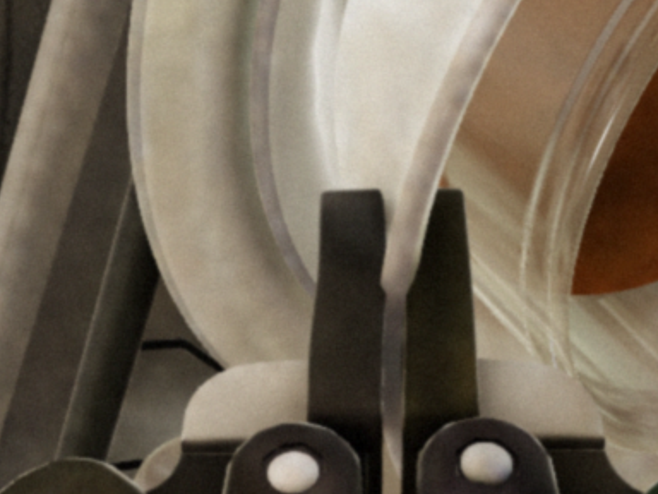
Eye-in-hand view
Query: Say the depth of the spot at (55, 139). I need it in inches. Tell me briefly.
Result: Roughly 9.8 inches.
Query: Say the depth of the spot at (28, 438). I need it in inches. Tell me briefly.
Result: Roughly 12.5 inches.
Query: Say the depth of the spot at (55, 299). I need it in inches. Tell me briefly.
Result: Roughly 11.6 inches.
Query: Say the depth of the spot at (117, 119). I need it in inches. Tell me briefly.
Result: Roughly 10.8 inches.
Query: Say the depth of the spot at (352, 74). I need it in inches. Tell me briefly.
Result: Roughly 6.1 inches.
Query: Say the depth of the spot at (21, 234). I need it in inches. Tell me briefly.
Result: Roughly 10.1 inches.
Query: Where along the depth axis is the spot at (124, 79), counting from the camera (inches)? Tell me briefly.
Result: About 10.6 inches.
